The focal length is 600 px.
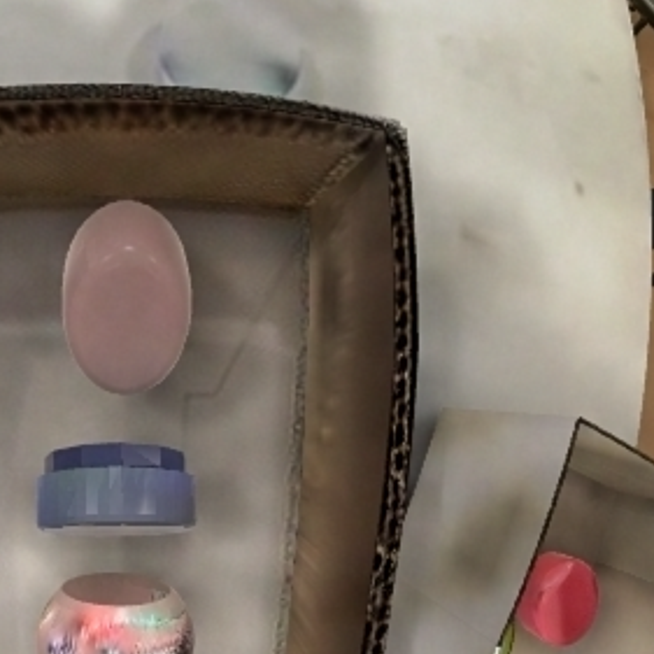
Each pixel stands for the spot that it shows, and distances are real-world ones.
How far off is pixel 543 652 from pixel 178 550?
0.138 metres

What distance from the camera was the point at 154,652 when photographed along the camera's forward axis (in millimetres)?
118

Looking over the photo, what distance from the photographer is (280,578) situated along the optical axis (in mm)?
158

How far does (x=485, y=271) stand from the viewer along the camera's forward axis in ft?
0.635

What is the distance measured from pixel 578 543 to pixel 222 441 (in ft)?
0.434

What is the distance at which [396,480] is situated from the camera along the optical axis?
4.24 inches

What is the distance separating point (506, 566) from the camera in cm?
12.4

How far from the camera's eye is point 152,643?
0.118m

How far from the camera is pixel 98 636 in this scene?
0.373 ft

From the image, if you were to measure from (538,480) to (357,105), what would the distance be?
0.123 m

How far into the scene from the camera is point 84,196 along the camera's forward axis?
15.2 centimetres

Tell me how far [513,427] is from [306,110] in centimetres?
8.8

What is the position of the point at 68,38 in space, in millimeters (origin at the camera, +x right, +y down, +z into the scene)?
(-71, -92, 159)

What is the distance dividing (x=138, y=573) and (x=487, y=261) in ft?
0.472

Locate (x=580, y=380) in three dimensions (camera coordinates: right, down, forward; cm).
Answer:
(9.1, 1.5, 20.3)

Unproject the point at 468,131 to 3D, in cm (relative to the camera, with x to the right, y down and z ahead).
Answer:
(5.1, -6.7, 19.8)

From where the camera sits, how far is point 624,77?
23.3 centimetres
